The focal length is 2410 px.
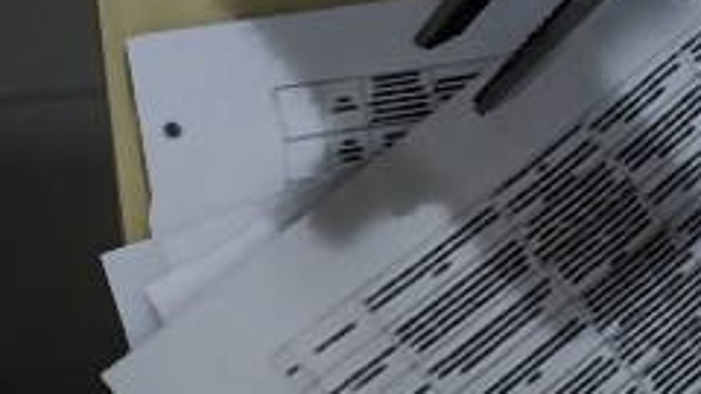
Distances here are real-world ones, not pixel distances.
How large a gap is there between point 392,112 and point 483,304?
0.256 ft

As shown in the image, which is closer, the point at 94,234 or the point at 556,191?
the point at 556,191

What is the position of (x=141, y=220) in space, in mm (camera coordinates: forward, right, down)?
(831, -72, 8)

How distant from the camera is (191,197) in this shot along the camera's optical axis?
83.1 cm

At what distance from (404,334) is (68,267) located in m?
0.810

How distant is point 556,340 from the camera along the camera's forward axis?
81.6cm

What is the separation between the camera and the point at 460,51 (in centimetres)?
85.2

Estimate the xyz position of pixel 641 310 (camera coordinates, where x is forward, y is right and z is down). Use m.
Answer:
(0.821, 0.099, 0.039)

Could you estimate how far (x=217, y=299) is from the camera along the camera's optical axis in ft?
2.652

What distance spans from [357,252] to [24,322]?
80.0cm

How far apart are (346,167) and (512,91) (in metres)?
0.090

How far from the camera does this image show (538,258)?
0.822 meters

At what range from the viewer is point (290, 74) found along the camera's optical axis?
84.4 cm

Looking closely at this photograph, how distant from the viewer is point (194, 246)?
2.707ft

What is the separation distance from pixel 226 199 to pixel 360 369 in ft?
0.253

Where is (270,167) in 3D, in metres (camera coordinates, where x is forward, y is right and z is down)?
(0.836, -0.028, -0.010)

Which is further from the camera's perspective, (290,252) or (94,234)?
(94,234)

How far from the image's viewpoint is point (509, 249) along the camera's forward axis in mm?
822

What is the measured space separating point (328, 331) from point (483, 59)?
11.6 centimetres

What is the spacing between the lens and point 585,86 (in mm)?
838
